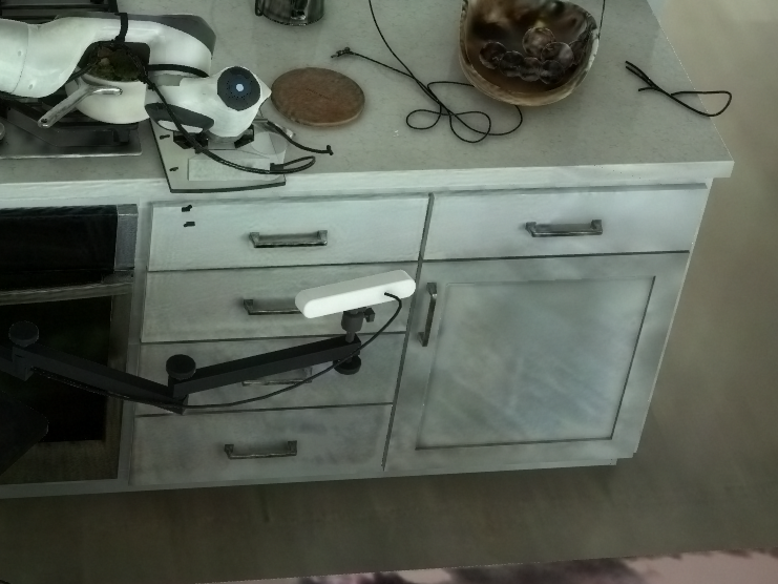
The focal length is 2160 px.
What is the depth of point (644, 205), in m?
4.180
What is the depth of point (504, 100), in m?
4.168
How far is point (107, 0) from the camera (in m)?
4.292
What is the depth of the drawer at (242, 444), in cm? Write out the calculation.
Physical size ≈ 53.1 cm
Edges: (130, 449), (386, 439)
Size in the image = √((386 - 130)² + (449 - 439)²) = 256 px
Distance from the camera = focal length × physical size / size in the image = 2160 × 53.1 / 256 = 448.0 cm
